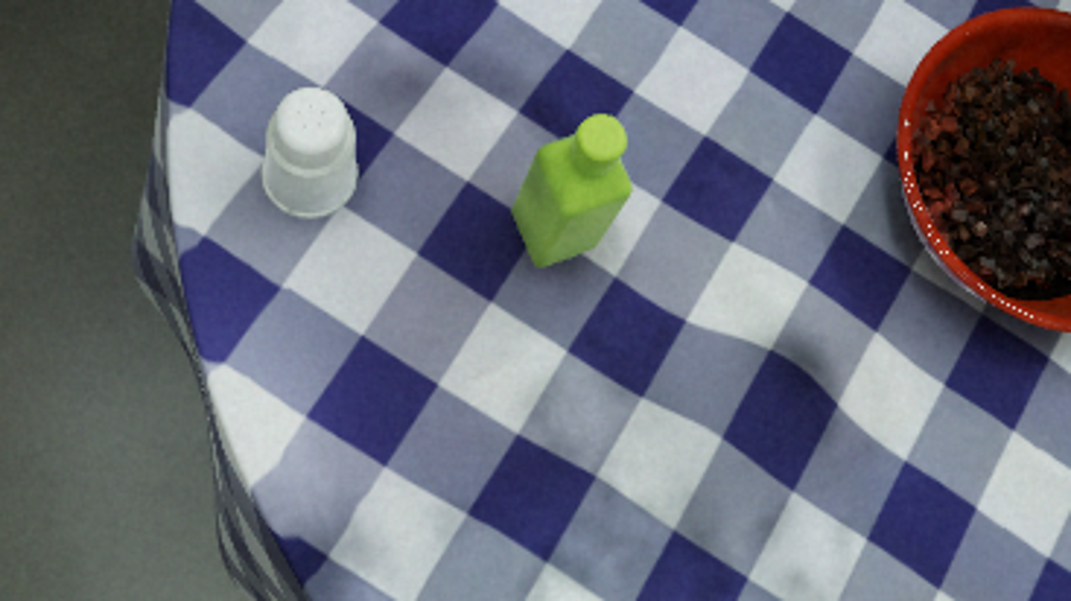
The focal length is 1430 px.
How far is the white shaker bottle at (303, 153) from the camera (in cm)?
61.1
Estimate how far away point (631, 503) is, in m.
0.642
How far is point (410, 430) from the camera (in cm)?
63.4
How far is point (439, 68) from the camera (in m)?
0.694
